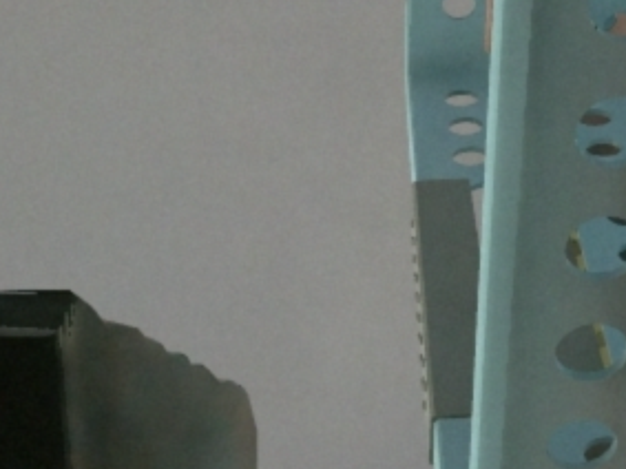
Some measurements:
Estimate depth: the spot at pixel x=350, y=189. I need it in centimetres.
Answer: 64.9
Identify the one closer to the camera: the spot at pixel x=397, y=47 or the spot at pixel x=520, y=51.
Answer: spot at pixel x=520, y=51
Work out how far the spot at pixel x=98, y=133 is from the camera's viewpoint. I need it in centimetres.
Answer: 62.9
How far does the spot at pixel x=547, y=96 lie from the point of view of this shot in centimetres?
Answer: 13.4
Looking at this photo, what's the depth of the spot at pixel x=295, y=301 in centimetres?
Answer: 69.8
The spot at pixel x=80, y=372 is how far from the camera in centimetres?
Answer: 3.0
